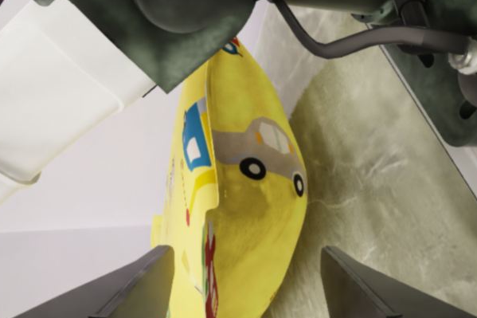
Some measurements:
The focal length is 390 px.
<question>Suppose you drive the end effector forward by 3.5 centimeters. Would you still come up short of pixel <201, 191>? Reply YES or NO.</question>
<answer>YES</answer>
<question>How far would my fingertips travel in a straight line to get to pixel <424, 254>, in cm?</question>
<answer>9.6 centimeters in a straight line.</answer>
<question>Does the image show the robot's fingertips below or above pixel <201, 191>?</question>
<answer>In the image, the robot's fingertips are below pixel <201, 191>.</answer>
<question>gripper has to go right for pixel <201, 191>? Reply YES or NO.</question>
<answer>NO</answer>
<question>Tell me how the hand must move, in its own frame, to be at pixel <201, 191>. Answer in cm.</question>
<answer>Go 2.6 centimeters left, 2.8 centimeters up and 6.7 centimeters forward.</answer>
